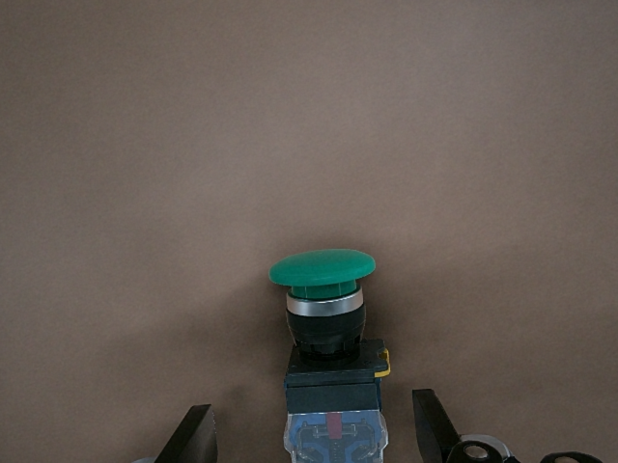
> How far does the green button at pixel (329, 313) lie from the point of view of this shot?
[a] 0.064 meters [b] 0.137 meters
[b]
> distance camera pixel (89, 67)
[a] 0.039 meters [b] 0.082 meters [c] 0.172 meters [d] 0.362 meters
[c]
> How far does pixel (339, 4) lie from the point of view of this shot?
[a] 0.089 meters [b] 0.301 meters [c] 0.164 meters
[c]
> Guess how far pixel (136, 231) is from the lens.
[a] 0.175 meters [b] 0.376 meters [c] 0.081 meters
[a]
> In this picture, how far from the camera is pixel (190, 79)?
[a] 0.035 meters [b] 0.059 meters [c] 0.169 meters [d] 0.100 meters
[c]
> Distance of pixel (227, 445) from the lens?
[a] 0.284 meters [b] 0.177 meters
[b]
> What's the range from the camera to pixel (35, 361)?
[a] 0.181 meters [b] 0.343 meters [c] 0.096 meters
[a]
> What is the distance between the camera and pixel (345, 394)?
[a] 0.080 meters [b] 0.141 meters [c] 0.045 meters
[b]
